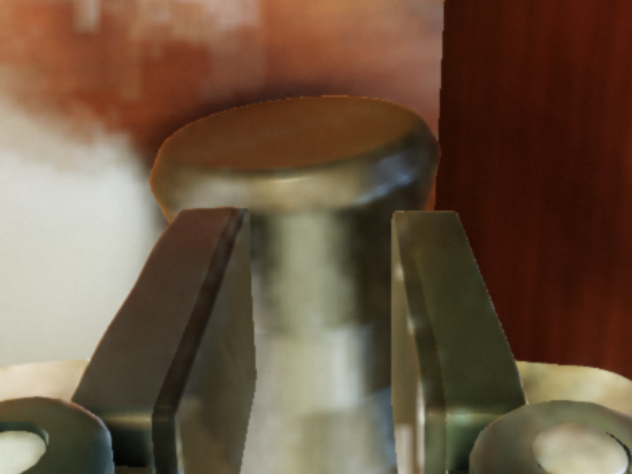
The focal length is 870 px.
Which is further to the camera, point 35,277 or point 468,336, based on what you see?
point 35,277

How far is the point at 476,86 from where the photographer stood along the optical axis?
0.411 feet

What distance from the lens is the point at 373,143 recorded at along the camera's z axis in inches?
3.88

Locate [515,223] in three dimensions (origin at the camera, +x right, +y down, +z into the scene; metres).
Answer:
(0.028, -0.002, 0.123)

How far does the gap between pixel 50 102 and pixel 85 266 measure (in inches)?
0.96

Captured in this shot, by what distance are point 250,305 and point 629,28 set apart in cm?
5.1

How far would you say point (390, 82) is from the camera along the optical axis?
131 millimetres

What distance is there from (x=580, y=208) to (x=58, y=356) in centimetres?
7.6

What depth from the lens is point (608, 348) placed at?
0.358 ft

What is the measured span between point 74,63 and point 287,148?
0.107 ft

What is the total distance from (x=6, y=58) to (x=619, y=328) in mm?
82

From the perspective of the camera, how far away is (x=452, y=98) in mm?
132

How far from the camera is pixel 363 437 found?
0.109 m

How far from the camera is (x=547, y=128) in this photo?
112 millimetres

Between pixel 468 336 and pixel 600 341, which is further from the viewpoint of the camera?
pixel 600 341

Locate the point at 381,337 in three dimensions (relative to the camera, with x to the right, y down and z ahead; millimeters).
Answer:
(8, 12, 108)

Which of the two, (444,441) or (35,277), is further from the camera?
(35,277)

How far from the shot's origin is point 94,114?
0.380 feet

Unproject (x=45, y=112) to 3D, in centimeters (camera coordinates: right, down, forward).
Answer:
(-3.5, -1.6, 11.3)

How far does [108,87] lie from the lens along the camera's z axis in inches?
4.53
